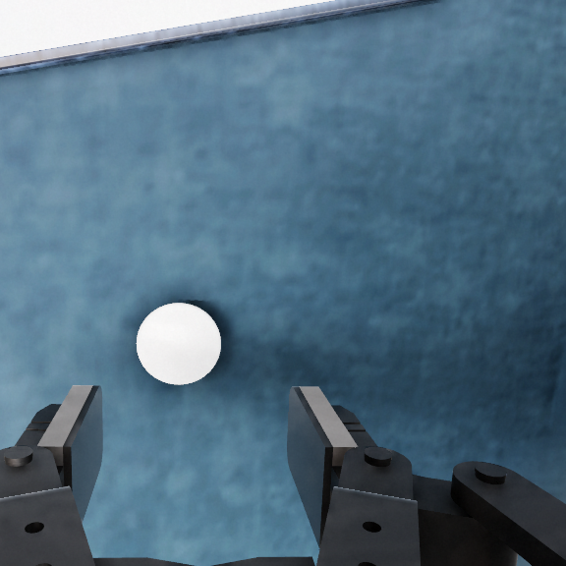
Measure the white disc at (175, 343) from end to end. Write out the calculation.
Physical size ≈ 2.8 cm
Edges: (136, 343), (220, 343)
Size in pixels = 220 - 136 = 84 px
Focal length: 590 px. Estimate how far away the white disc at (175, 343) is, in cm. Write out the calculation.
Distance from the camera = focal length * physical size / size in pixels = 590 * 2.8 / 84 = 19.7 cm
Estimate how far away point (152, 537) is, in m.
0.221
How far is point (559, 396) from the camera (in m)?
0.215
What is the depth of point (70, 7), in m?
0.180
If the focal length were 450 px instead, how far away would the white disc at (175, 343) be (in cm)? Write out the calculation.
Distance from the camera = focal length * physical size / size in pixels = 450 * 2.8 / 84 = 15.0 cm
